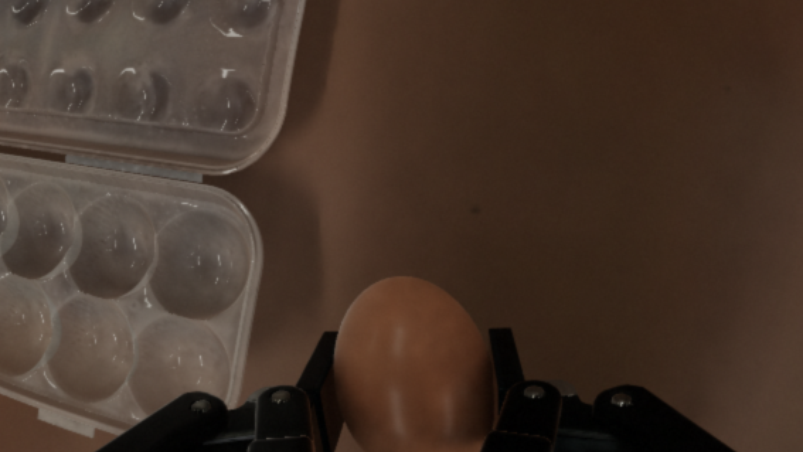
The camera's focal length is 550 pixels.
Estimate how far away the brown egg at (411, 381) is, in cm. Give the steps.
Physical size: about 4.0 cm
Opposite edges: (334, 381), (492, 381)
Size in the image = 492 - 334 = 158 px
Distance = focal length * physical size / size in the image = 550 * 4.0 / 158 = 13.9 cm
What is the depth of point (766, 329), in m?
0.271
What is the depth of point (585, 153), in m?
0.254
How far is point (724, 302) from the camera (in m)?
0.267
